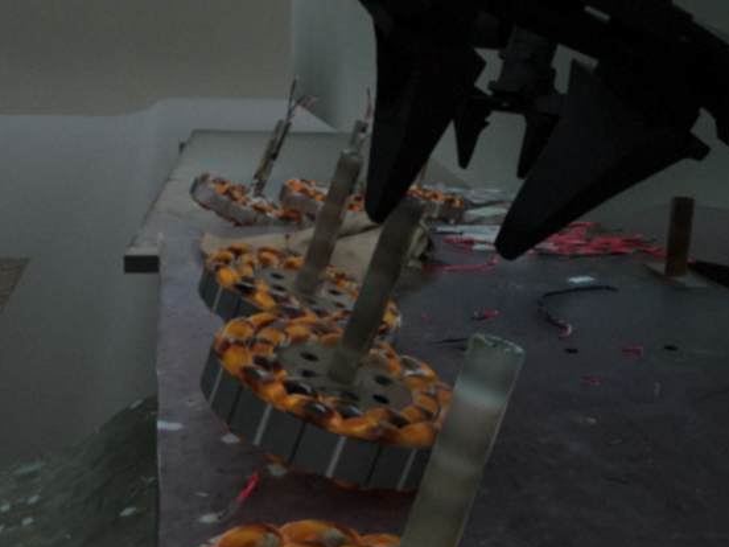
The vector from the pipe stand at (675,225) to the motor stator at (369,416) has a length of 0.476 m.
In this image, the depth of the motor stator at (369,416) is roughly 0.427 m.
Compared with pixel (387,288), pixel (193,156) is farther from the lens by 1.259 m.
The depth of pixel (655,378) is 0.587 m.
